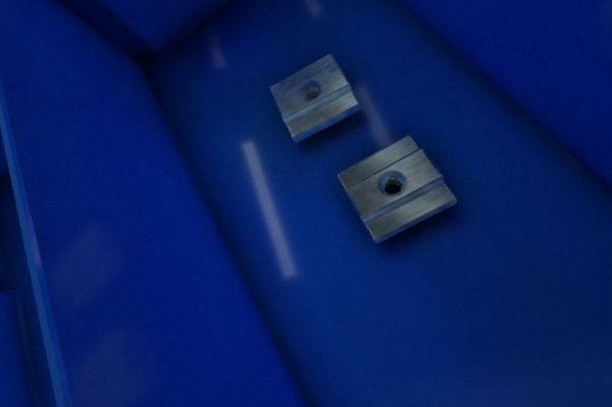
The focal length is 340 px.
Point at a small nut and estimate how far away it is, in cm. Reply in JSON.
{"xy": [369, 176], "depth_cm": 7.7}
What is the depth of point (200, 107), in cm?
11.3
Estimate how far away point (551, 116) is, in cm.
7.2
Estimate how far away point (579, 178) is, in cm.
7.2
